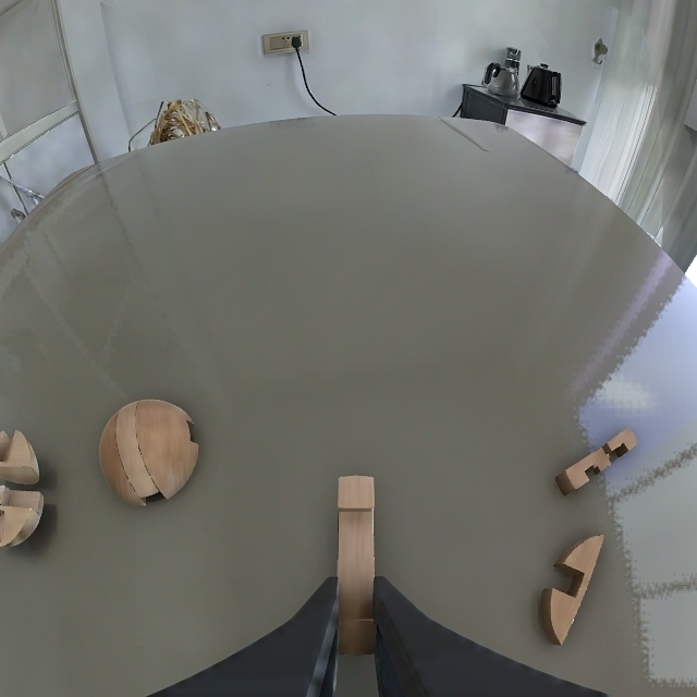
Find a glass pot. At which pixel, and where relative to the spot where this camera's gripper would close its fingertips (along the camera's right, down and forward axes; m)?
(506,83), offset (0.552, -0.997, 0.801)

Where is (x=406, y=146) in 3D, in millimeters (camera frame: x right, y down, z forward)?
(79, -274, 415)

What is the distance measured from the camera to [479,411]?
0.556ft

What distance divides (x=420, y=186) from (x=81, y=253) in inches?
14.25

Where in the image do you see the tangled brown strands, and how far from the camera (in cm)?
(169, 123), 73.3 cm

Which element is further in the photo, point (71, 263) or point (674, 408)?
point (71, 263)

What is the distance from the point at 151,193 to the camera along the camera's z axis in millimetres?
351

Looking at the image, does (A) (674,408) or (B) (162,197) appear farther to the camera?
(B) (162,197)

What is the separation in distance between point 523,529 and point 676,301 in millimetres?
288

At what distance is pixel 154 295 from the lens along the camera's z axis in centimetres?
22.9

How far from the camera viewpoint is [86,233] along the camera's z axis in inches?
11.98

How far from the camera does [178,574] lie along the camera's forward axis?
0.12m

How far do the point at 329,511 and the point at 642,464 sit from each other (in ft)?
0.57

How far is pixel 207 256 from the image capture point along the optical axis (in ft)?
0.84

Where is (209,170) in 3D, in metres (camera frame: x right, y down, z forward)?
(-0.176, -0.225, 0.379)

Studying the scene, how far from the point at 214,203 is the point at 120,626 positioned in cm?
35.2

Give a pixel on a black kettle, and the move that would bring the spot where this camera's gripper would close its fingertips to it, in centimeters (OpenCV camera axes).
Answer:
(536, 90), offset (69.2, -102.1, 82.7)

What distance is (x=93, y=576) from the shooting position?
4.33 inches

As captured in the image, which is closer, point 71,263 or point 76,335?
point 76,335

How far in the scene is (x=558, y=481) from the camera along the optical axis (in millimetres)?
140
